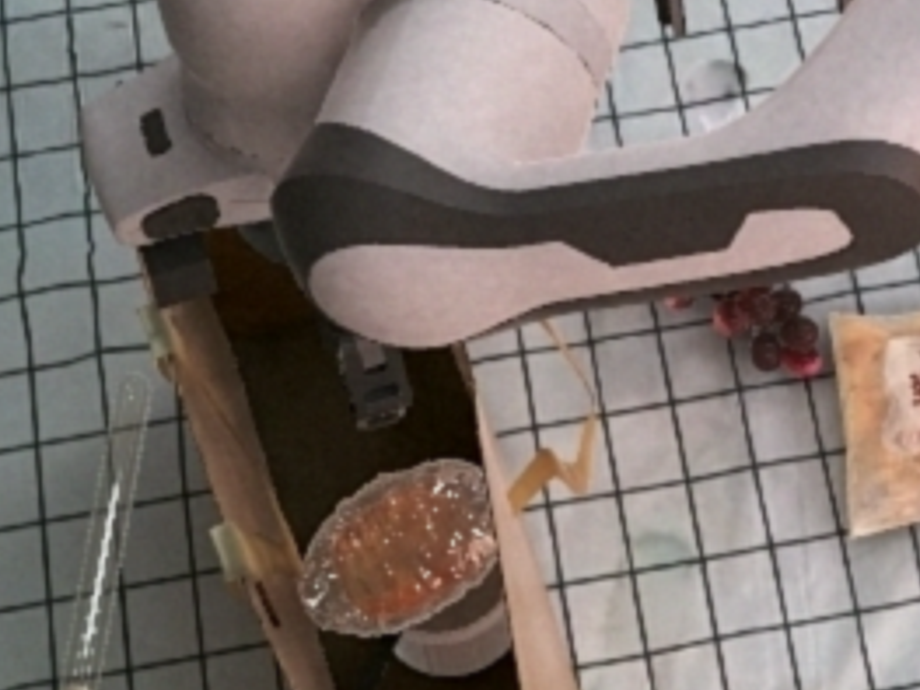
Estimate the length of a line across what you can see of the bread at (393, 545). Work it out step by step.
True size ≈ 7.7 cm
Endpoints: (377, 476), (412, 623)
Size in the image = √((412 − 377)² + (623 − 476)²) = 151 px
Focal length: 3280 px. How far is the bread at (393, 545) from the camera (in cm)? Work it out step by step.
Distance from the camera = focal length × true size ÷ size in the image = 3280 × 7.7 ÷ 151 = 167.3 cm
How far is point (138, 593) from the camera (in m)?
1.775
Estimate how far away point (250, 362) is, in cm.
184.8
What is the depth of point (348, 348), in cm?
136.6
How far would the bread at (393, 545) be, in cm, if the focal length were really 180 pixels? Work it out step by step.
Distance from the camera = focal length × true size ÷ size in the image = 180 × 7.7 ÷ 151 = 9.2 cm
